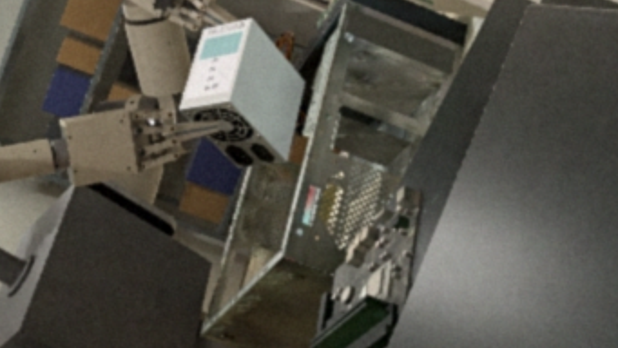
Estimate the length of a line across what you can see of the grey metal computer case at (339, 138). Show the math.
True size ≈ 54.7 cm
Edge pixels: (237, 347), (408, 0)
Size in pixels = sqrt((408 - 237)^2 + (347 - 0)^2) = 387 px
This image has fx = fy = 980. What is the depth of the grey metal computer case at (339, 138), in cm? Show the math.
Depth = focal length * true size / size in pixels = 980 * 54.7 / 387 = 138.5 cm
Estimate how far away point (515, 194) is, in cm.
53.7
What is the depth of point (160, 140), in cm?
127.9
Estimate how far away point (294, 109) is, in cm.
139.1
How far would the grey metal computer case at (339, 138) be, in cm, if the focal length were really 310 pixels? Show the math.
Depth = focal length * true size / size in pixels = 310 * 54.7 / 387 = 43.8 cm
